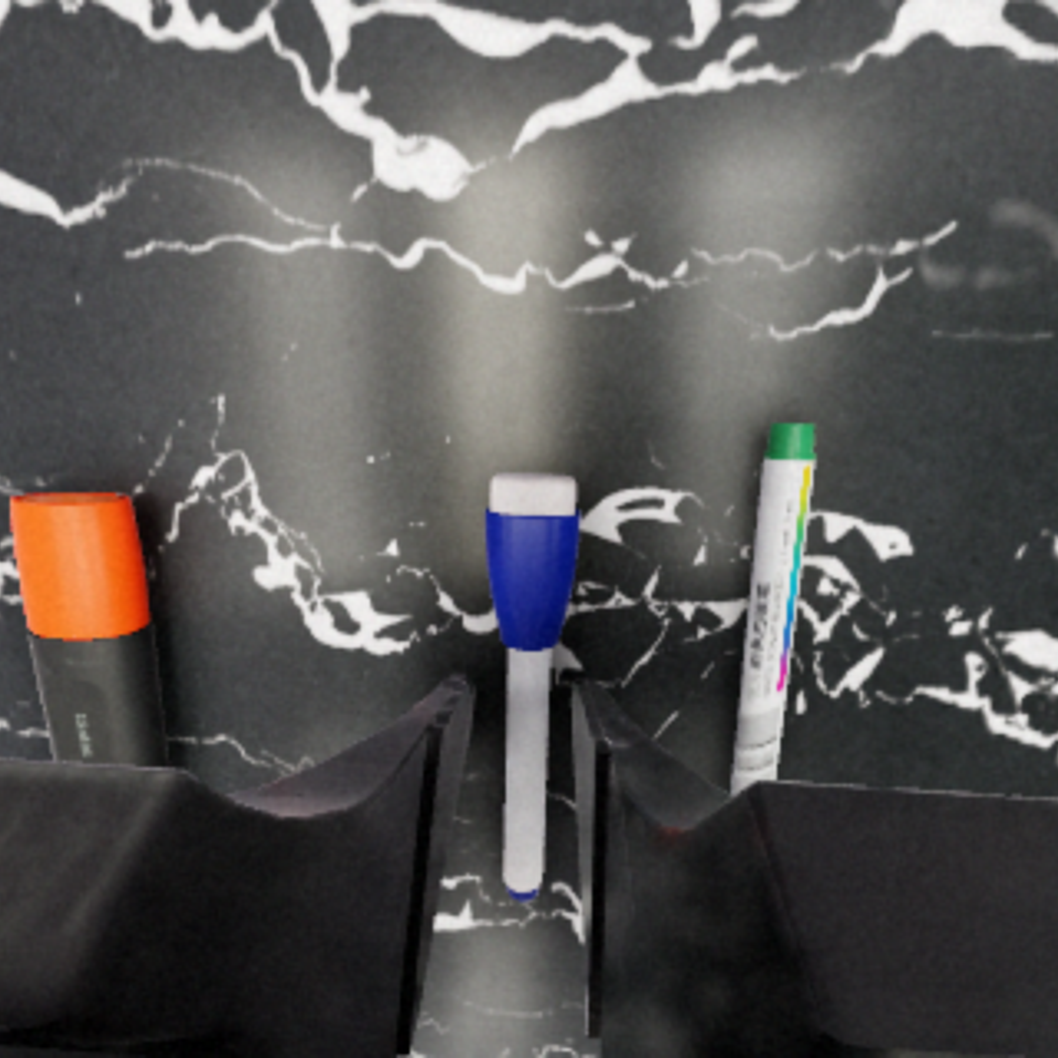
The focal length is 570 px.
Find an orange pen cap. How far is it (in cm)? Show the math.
Position in the image: (77, 543)
Opposite edges: (70, 493), (90, 637)
Size in pixels = sqrt((90 - 70)^2 + (637 - 493)^2) = 145 px
Physical size: about 3.4 cm
Depth = focal length * physical size / size in pixels = 570 * 3.4 / 145 = 13.4 cm
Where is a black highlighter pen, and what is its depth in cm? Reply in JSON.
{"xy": [104, 692], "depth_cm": 13.7}
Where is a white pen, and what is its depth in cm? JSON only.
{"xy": [755, 715], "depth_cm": 13.6}
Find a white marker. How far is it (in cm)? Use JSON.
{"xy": [533, 676], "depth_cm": 13.5}
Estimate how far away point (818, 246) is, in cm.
12.4
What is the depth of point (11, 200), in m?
0.13
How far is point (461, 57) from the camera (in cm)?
12.0
